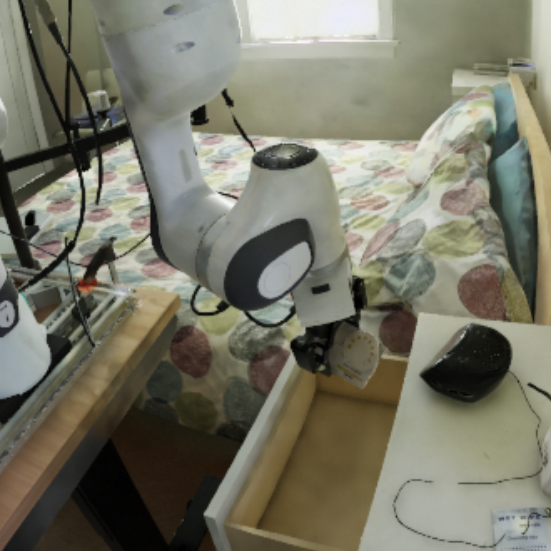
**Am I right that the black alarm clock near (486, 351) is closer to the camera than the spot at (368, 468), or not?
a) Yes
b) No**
a)

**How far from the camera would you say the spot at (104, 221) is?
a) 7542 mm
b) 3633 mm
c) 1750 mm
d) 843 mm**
c)

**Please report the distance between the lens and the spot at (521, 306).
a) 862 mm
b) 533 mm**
a)

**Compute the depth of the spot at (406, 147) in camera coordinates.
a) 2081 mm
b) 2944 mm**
a)

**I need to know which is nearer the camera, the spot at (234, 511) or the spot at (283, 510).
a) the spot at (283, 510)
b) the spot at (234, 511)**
b)

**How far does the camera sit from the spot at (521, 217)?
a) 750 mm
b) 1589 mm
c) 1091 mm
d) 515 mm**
c)

